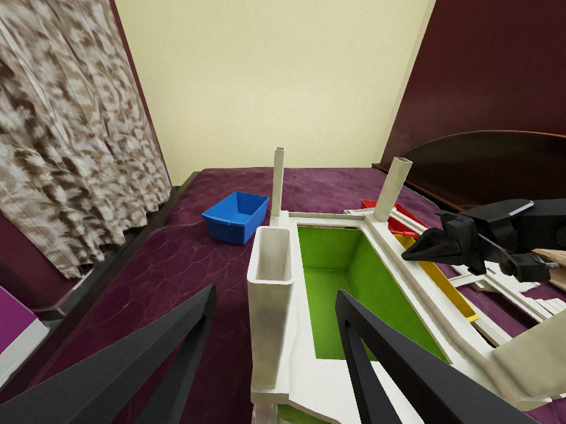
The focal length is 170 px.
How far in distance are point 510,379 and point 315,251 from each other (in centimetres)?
35.7

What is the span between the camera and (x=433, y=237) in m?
0.318

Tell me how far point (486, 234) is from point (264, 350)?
375 millimetres

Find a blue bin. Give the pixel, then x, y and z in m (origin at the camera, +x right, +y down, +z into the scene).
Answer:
[242,224], at (-0.187, 0.056, 0.795)

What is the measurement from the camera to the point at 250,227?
902 millimetres

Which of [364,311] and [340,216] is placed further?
[340,216]

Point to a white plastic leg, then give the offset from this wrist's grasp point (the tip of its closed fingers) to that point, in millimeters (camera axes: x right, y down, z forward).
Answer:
(275,297), offset (0, -11, -25)

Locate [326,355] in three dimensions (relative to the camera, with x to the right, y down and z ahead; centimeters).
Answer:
(8.7, 28.6, 34.6)

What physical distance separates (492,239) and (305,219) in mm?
320

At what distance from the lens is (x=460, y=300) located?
0.562 m

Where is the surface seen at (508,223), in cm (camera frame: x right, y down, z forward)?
(34.1, 1.7, 26.3)

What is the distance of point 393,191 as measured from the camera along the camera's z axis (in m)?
0.380

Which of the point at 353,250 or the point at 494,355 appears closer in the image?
the point at 494,355

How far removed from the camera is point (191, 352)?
0.077 meters

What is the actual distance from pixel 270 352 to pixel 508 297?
42.08 inches

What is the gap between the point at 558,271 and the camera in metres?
0.779

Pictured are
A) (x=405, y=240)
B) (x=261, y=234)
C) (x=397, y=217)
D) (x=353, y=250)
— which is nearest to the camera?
(x=261, y=234)

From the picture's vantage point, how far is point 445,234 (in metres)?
0.300

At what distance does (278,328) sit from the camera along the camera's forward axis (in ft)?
0.299
